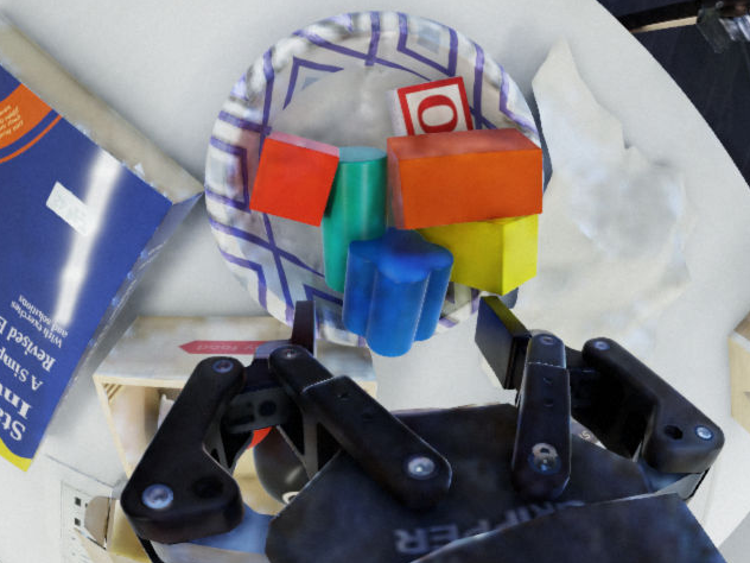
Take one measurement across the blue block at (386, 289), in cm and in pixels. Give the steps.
True size: about 4.2 cm
Endpoints: (345, 279), (443, 304)
Size in the image = sqrt((443 - 345)^2 + (304 - 279)^2) = 101 px
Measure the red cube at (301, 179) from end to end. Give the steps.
True size: about 2.9 cm
Endpoints: (257, 168), (330, 187)
Size in the image = sqrt((330 - 257)^2 + (187 - 168)^2) = 75 px
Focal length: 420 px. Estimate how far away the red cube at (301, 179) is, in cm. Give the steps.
Depth = focal length * true size / size in the image = 420 * 2.9 / 75 = 16.2 cm
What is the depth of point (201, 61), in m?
0.185
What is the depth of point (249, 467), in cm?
26.9
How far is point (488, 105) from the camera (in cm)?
17.0
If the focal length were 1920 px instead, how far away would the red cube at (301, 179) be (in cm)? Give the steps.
Depth = focal length * true size / size in the image = 1920 * 2.9 / 75 = 74.2 cm
